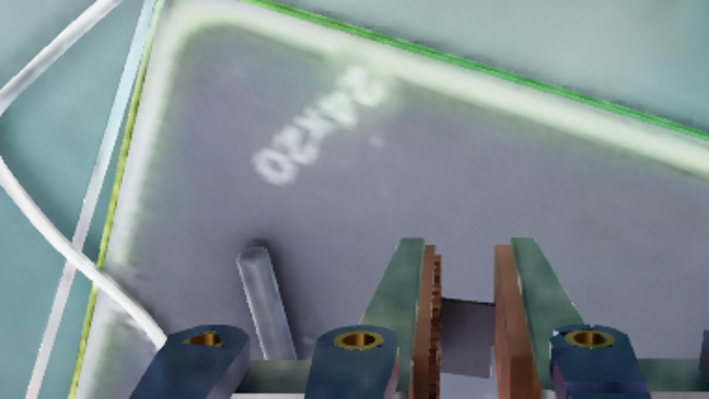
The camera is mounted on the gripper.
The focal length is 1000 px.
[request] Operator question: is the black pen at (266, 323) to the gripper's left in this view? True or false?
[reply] true
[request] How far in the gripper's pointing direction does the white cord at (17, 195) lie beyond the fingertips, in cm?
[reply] 8.5 centimeters
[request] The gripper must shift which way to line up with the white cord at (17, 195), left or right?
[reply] left
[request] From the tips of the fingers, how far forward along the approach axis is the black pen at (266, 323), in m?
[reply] 0.090 meters
